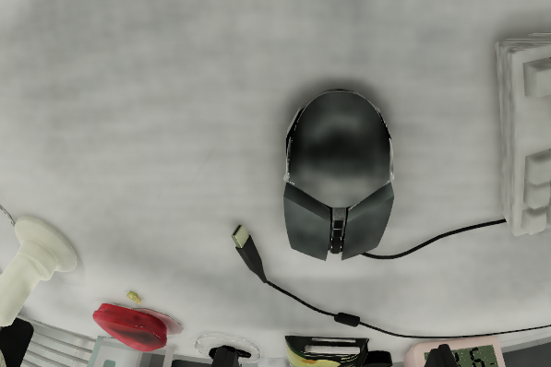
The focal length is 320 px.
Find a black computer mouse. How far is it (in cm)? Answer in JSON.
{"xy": [324, 142], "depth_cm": 15.6}
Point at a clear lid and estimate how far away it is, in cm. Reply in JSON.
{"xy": [249, 343], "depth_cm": 36.5}
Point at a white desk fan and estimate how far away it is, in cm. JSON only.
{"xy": [2, 299], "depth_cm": 17.9}
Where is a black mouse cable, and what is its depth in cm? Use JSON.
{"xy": [241, 242], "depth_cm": 22.5}
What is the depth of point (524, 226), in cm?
18.9
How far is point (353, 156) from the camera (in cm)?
15.8
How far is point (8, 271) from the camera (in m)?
0.198
